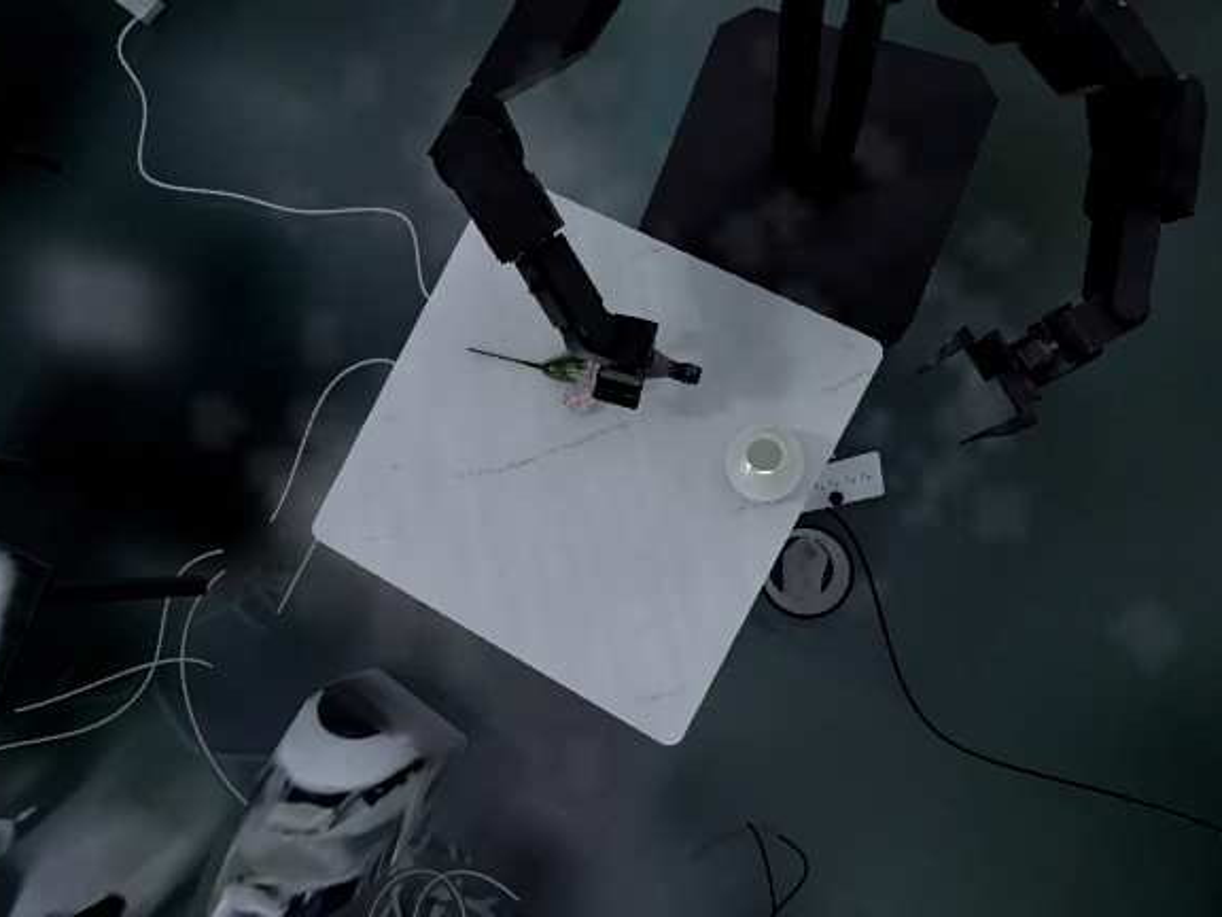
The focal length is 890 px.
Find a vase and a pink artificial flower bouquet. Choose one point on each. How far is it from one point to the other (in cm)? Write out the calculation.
Vase: pixel (769, 455), depth ≈ 135.2 cm
Pink artificial flower bouquet: pixel (571, 398), depth ≈ 142.1 cm
Offset across the image ≈ 31.5 cm
Depth offset = 142.1 - 135.2 = 6.9 cm
Straight-line distance = sqrt(offset across the image^2 + depth offset^2) = sqrt(31.5^2 + 6.9^2) = 32.2 cm
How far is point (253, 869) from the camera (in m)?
1.839
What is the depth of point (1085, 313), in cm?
107.3
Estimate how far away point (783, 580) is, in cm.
196.4
